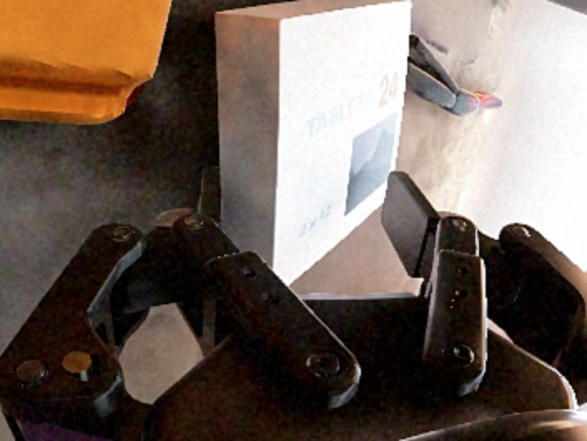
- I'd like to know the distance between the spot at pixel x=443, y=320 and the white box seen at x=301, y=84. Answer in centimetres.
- I'd say 7.1 cm.
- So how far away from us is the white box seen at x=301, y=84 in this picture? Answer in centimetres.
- Close to 12.2 cm.
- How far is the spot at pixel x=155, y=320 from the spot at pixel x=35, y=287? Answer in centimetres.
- Roughly 5.6 cm in a straight line.
